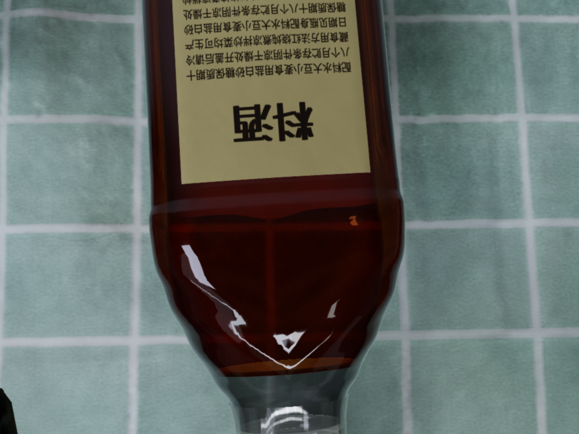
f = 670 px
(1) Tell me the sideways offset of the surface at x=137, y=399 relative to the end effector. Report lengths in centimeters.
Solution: Looks like 5.6 centimeters to the left.
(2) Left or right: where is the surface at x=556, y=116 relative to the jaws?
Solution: Right for the surface at x=556, y=116.
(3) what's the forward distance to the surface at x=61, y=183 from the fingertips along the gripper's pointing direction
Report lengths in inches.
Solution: 5.2 inches forward.
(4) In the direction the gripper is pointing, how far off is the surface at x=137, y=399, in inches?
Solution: Looks like 4.0 inches.
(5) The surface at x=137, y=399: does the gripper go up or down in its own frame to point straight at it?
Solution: It's down.
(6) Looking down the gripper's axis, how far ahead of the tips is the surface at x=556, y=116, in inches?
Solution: 6.0 inches in the pointing direction.
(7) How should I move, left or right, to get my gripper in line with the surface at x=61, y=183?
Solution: Left for the surface at x=61, y=183.
